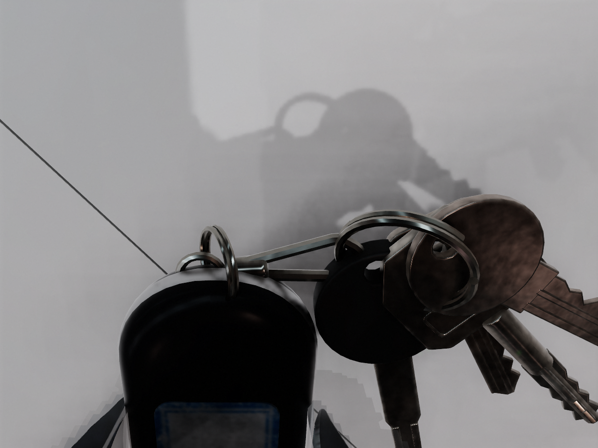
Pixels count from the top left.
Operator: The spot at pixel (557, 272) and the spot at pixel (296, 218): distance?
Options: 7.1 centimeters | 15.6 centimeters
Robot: 7.1 centimeters
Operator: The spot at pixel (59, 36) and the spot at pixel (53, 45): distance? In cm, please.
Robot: 0.3 centimeters
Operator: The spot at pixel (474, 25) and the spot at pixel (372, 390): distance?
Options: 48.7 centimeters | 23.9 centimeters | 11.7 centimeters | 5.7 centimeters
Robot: 11.7 centimeters
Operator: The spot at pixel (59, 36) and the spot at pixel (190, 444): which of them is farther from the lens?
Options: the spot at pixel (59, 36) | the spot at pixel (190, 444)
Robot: the spot at pixel (59, 36)
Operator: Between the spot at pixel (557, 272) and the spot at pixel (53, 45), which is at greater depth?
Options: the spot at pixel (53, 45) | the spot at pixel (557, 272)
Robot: the spot at pixel (53, 45)
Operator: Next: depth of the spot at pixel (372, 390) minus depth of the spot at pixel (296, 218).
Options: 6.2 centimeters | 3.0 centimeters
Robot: 3.0 centimeters
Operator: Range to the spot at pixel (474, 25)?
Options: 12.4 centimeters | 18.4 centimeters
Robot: 12.4 centimeters
